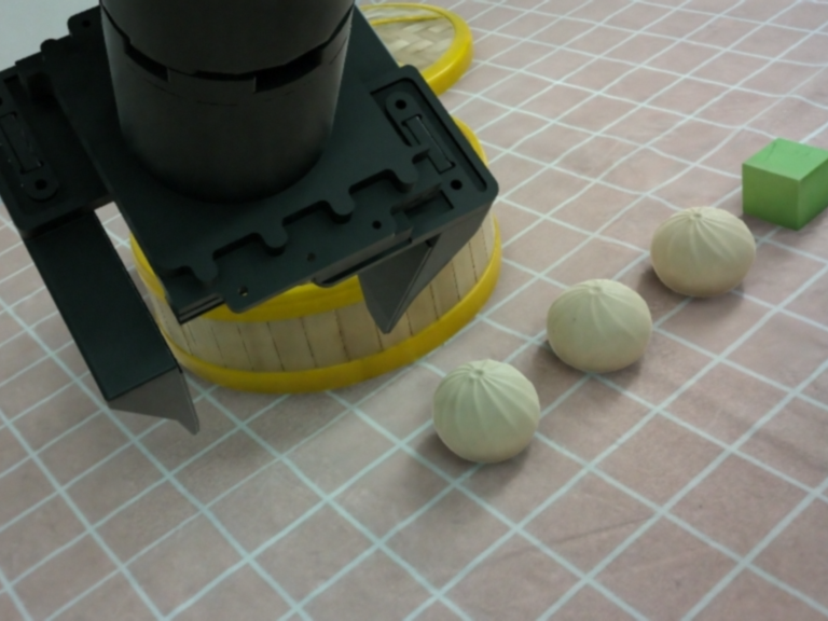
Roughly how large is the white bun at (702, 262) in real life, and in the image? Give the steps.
True span ≈ 4.8 cm
Edges: (702, 207), (702, 296)
Span in the image = 296 - 207 = 89 px
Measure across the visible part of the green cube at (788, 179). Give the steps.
True span ≈ 4.8 cm
Edges: (776, 224), (798, 142)
Span in the image = √((798 - 776)² + (224 - 142)²) = 85 px
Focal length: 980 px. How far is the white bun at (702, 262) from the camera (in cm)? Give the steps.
Distance = focal length × true span / span in the image = 980 × 4.8 / 89 = 52.9 cm
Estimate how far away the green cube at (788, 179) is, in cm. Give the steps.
Distance = focal length × true span / span in the image = 980 × 4.8 / 85 = 55.3 cm
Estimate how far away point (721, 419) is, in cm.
45.5
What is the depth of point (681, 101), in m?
0.686
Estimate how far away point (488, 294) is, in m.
0.564
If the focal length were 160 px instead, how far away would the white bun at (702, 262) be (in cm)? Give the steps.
Distance = focal length × true span / span in the image = 160 × 4.8 / 89 = 8.6 cm
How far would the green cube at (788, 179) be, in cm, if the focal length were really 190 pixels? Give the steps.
Distance = focal length × true span / span in the image = 190 × 4.8 / 85 = 10.7 cm
